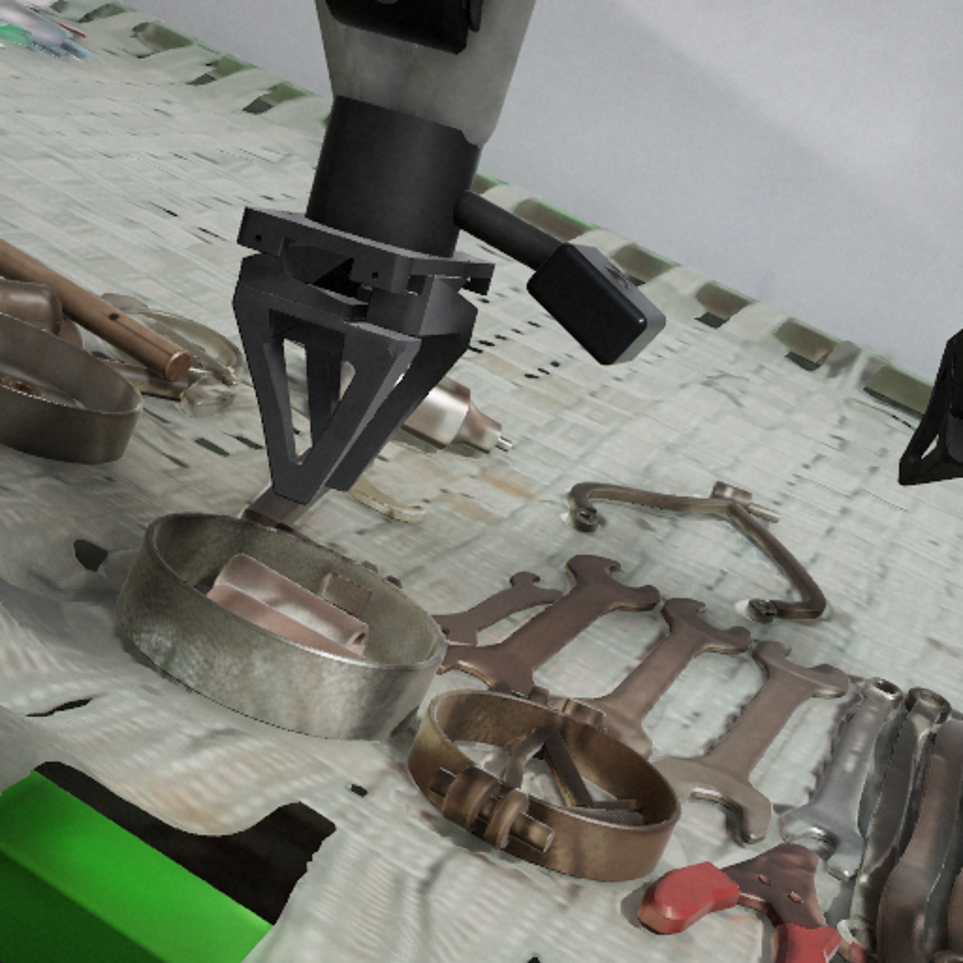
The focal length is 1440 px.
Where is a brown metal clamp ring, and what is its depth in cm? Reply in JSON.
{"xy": [606, 834], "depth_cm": 50.8}
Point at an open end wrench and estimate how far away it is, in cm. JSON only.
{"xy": [689, 629], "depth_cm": 79.6}
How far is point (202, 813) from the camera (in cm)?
45.4
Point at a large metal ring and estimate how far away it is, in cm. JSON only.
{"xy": [412, 646], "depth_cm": 61.9}
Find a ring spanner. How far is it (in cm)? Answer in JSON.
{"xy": [896, 920], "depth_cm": 53.8}
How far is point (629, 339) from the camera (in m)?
0.491
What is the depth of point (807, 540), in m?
0.990
